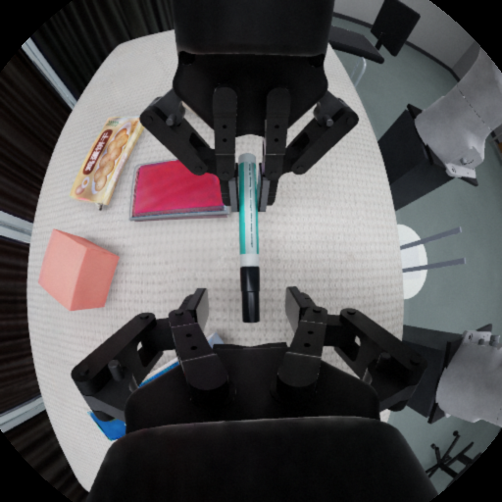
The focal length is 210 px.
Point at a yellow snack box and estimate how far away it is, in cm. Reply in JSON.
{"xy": [88, 185], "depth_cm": 22.5}
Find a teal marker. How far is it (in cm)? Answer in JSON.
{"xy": [246, 184], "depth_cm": 17.3}
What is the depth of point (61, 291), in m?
0.16
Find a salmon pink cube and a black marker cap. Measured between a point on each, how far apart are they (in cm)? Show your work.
Salmon pink cube: at (70, 259), depth ≈ 16.4 cm
Black marker cap: at (247, 285), depth ≈ 16.1 cm
Difference in the image plane ≈ 18.6 cm
Depth difference = 16.4 - 16.1 = 0.3 cm
Straight-line distance = √(difference in the image plane² + depth difference²) = √(18.6² + 0.3²) = 18.6 cm
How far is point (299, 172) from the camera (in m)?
0.14
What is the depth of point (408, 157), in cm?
34.2
